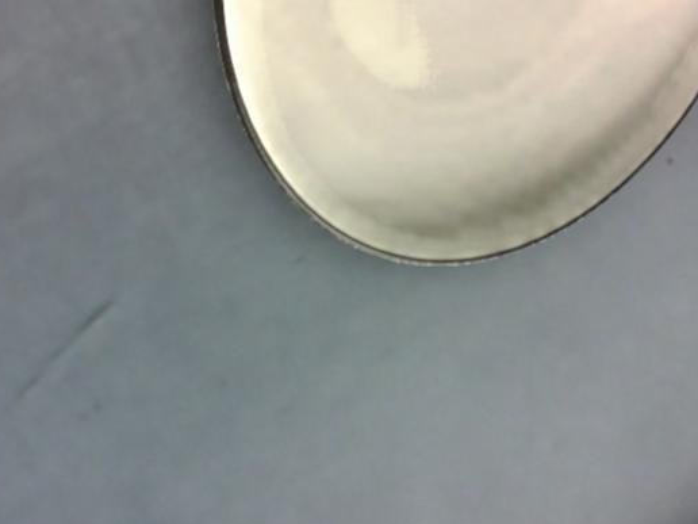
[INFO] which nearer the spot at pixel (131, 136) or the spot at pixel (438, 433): The spot at pixel (131, 136).
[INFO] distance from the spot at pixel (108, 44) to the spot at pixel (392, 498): 20.0 centimeters.
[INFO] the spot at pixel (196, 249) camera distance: 31.8 centimeters.
